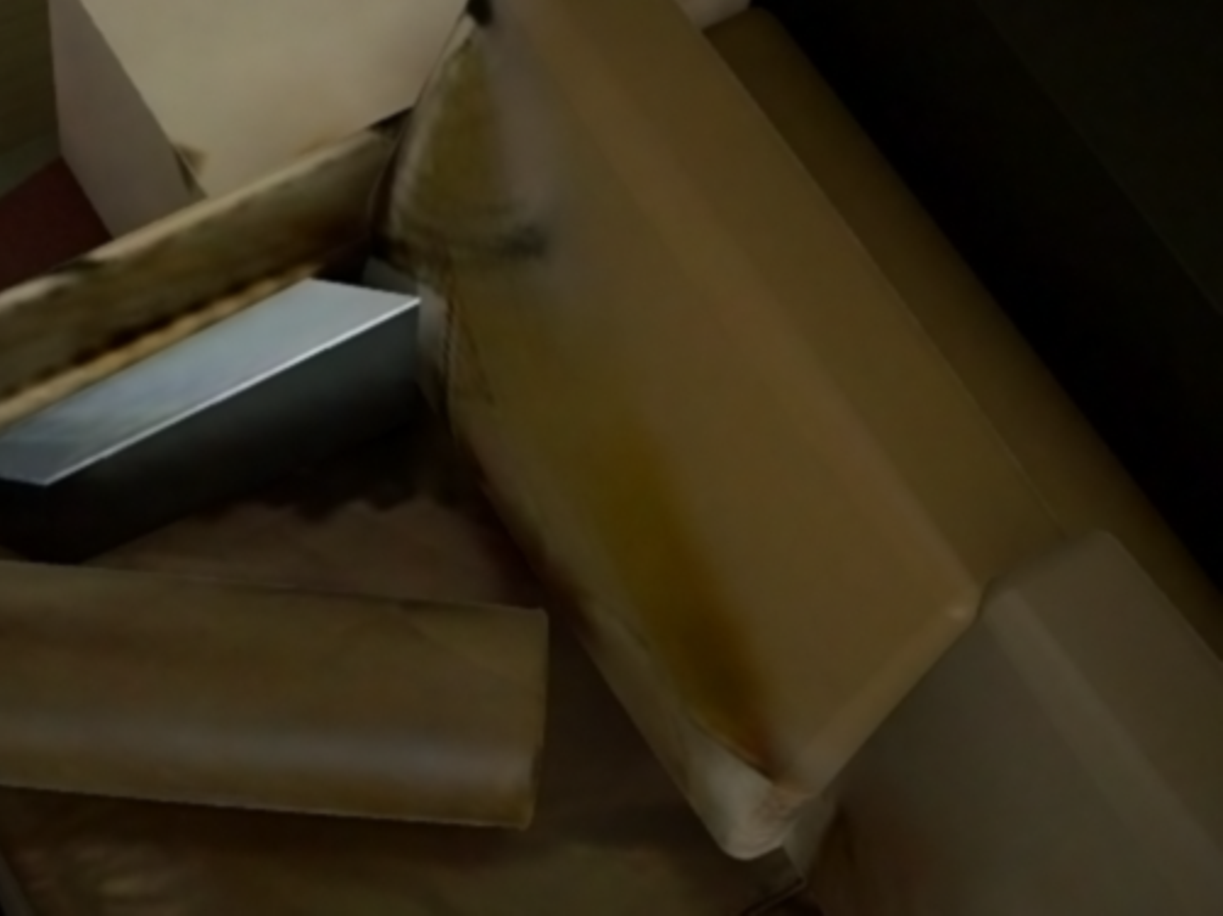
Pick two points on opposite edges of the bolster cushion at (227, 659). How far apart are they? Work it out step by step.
Real span ≈ 17.1 cm
Opposite edges: (215, 803), (234, 579)
Apparent span = sqrt((234 - 215)^2 + (803 - 579)^2) = 225 px
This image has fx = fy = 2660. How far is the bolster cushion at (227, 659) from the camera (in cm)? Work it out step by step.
Depth = focal length * real span / apparent span = 2660 * 17.1 / 225 = 202.2 cm
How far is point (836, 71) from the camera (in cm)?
224.0
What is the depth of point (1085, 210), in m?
1.983
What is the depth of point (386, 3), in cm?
258.4
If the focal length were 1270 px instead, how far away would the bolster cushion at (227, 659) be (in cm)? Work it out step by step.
Depth = focal length * real span / apparent span = 1270 * 17.1 / 225 = 96.5 cm
